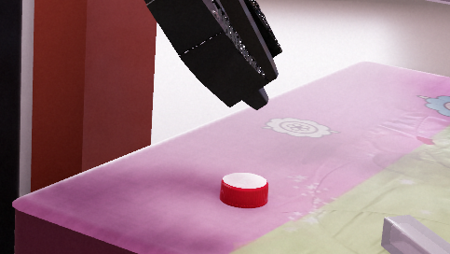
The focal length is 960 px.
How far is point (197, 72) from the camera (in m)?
0.486
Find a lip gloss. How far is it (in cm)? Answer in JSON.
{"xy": [412, 247], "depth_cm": 52.2}
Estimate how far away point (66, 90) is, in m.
1.246
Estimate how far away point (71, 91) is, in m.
1.242
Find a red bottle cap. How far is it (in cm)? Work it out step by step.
Position in the image: (247, 195)
Opposite edges: (220, 190), (268, 190)
Apparent span = 268 − 220 = 48 px
Real span ≈ 3.0 cm
Distance from the camera = focal length × real span / apparent span = 960 × 3.0 / 48 = 60.0 cm
